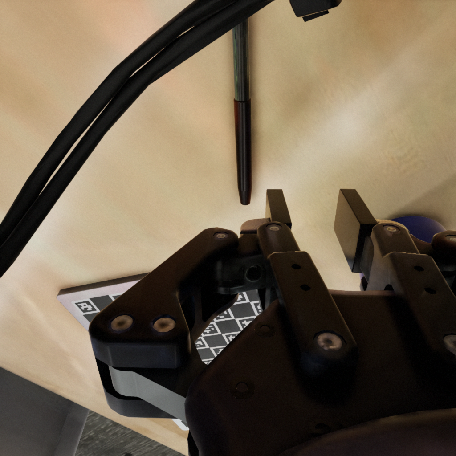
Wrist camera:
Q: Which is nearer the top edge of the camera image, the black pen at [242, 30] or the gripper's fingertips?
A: The black pen at [242, 30] is nearer the top of the camera image than the gripper's fingertips.
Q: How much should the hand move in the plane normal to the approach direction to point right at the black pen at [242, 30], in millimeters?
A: Shift 33 millimeters left and 76 millimeters up.
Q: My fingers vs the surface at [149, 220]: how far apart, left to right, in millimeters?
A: It's 101 millimeters left.
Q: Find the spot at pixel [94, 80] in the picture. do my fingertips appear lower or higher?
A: The fingertips are lower in the picture.
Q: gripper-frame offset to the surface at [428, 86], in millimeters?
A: Move 69 millimeters right, 49 millimeters up and 59 millimeters forward.
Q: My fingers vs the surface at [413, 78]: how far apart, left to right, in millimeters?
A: It's 60 millimeters right.
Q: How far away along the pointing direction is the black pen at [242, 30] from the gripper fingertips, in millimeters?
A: Roughly 47 millimeters.
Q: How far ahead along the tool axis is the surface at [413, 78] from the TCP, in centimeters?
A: 5.8 centimeters or so.
